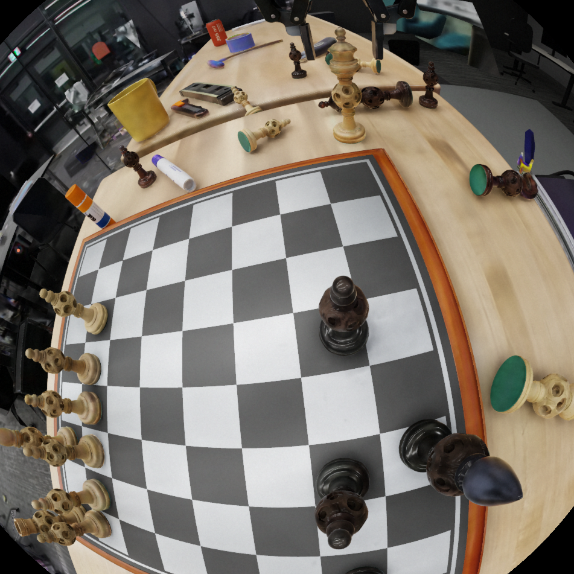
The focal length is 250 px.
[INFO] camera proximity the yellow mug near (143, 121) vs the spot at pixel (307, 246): the spot at pixel (307, 246)
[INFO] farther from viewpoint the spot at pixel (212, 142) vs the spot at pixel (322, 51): the spot at pixel (322, 51)
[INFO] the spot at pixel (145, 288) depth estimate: 188 mm
